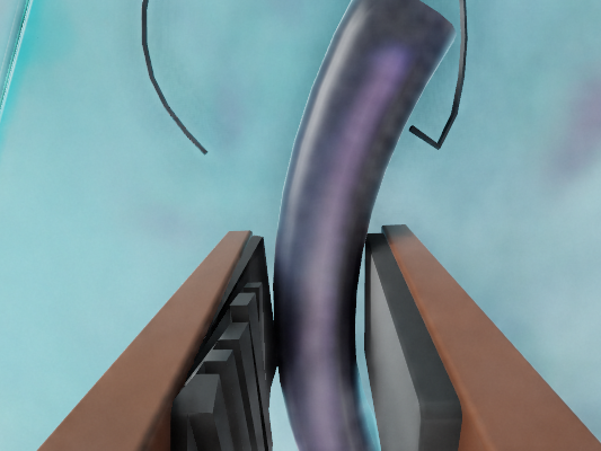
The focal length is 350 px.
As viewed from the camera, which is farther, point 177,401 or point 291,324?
point 291,324

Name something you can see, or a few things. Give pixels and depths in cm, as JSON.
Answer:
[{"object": "black headband", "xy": [326, 204], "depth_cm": 4.8}, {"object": "thin dark cord", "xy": [448, 124], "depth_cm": 5.5}]

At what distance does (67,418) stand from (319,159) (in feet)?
0.121

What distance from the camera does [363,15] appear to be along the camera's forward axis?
44 millimetres

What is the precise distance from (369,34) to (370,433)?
0.212ft

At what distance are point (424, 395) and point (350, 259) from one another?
0.083 ft

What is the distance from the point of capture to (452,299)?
0.120 ft

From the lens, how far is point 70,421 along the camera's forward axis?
2.6 centimetres

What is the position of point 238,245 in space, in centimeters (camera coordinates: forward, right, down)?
(5.4, -1.0, 0.3)

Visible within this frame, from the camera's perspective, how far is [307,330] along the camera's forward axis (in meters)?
0.052

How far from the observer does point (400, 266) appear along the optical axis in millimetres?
45

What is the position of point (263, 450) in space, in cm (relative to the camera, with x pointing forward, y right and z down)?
(4.4, -0.5, 2.8)

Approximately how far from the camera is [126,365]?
3.1 centimetres

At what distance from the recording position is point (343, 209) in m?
0.048

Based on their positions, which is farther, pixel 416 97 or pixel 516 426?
pixel 416 97

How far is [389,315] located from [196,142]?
2.12 inches

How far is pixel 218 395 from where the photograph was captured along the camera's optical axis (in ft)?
0.094
